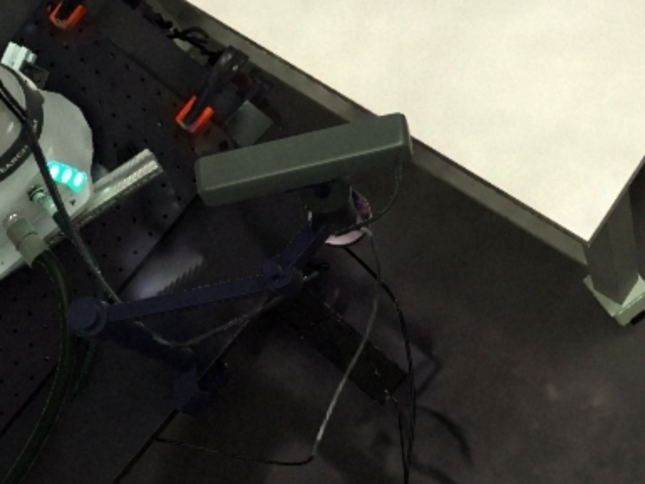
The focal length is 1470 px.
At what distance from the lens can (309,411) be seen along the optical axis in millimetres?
2352

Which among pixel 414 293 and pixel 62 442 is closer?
pixel 62 442

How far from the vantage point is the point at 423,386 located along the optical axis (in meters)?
2.318

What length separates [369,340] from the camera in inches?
92.67

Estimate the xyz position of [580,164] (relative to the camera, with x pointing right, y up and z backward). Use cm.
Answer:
(27.5, 8.2, -155.4)

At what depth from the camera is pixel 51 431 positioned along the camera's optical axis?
1606 millimetres

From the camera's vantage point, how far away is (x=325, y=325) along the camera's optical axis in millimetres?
2288

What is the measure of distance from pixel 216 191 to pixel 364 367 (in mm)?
1124

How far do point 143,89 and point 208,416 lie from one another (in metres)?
0.861

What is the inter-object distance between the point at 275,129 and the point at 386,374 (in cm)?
72.2

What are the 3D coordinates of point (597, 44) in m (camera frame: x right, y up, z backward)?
(0.297, 0.213, -1.579)

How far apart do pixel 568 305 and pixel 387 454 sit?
37.0cm

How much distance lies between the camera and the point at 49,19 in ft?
5.598

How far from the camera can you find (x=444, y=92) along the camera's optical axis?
160.7cm

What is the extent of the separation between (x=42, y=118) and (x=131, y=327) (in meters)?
0.258

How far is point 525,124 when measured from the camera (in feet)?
5.177

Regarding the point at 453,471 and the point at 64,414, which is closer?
the point at 64,414

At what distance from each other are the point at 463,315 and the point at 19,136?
102.5 cm

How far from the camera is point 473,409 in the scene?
7.520 ft

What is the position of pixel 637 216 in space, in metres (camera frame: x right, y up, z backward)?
(0.496, 0.040, -2.296)

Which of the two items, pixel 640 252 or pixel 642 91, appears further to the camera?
pixel 640 252
